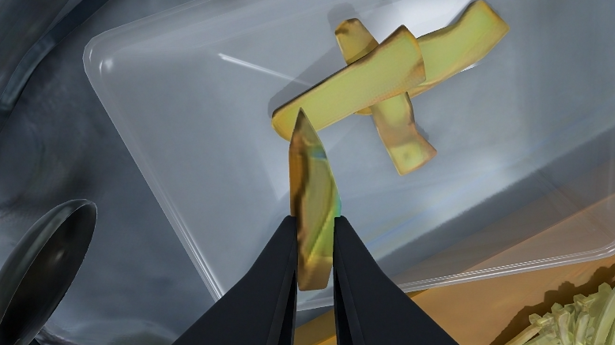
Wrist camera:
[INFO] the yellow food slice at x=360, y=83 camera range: 17.3 centimetres
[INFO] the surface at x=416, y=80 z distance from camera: 16.7 centimetres
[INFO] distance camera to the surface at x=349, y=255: 8.3 centimetres
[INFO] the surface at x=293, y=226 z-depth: 9.9 centimetres
